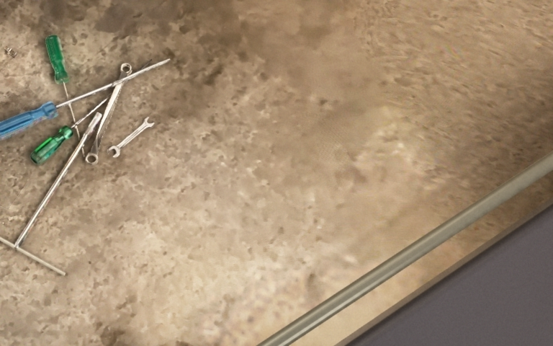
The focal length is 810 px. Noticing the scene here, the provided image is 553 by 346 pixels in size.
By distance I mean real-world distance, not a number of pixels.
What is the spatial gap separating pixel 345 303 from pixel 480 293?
0.210 m

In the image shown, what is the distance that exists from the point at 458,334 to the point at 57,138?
2.690 ft

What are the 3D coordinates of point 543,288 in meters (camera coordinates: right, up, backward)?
(0.417, -0.181, -1.262)

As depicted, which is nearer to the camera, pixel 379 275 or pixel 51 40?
pixel 379 275

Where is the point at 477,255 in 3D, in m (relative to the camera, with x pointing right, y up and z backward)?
(0.316, -0.129, -1.267)

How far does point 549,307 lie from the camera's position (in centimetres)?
125.7

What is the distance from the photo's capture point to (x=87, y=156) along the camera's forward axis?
1.550m

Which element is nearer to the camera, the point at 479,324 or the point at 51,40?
the point at 479,324

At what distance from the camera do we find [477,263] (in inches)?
49.31

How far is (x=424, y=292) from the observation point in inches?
48.57

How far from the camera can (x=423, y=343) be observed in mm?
1201

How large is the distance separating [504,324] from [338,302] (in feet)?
0.840

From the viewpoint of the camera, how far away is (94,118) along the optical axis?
1565mm

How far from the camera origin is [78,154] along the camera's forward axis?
154.9cm

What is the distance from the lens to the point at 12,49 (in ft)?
5.145

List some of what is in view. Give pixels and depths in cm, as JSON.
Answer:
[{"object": "silver ring spanner", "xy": [115, 97], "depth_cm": 157.7}, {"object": "small open-ended spanner", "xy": [130, 137], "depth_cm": 158.3}, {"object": "blue handled screwdriver", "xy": [19, 121], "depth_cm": 151.6}, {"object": "green handled screwdriver", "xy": [53, 51], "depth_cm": 156.7}]

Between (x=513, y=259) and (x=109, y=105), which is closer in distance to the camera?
(x=513, y=259)

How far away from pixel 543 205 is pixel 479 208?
0.347ft
